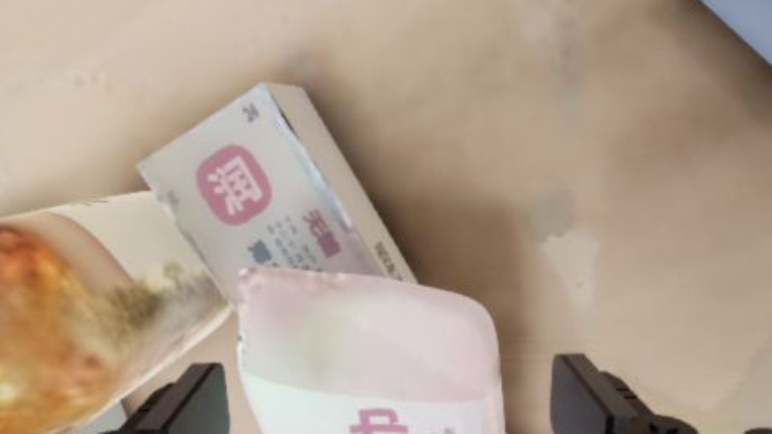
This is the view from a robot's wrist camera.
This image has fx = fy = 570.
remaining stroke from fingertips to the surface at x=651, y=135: 7.8 centimeters
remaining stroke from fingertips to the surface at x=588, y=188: 8.2 centimeters
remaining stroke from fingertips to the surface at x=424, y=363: 2.8 centimeters
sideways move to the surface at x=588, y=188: Right: 7.9 centimeters
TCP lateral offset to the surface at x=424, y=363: Right: 1.1 centimeters
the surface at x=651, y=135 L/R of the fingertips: Right
